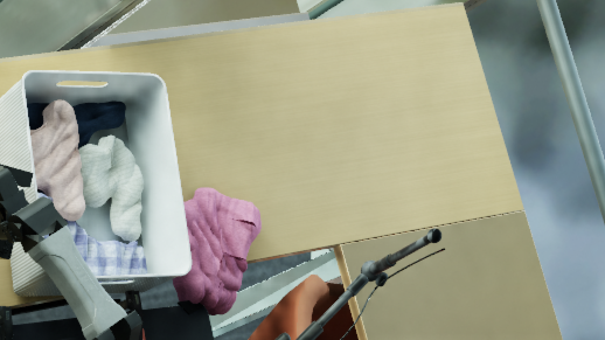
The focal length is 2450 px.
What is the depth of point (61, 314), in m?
5.235
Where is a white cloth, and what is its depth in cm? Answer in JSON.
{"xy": [123, 179], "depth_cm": 448.0}
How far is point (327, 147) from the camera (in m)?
4.822
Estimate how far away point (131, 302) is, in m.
4.415
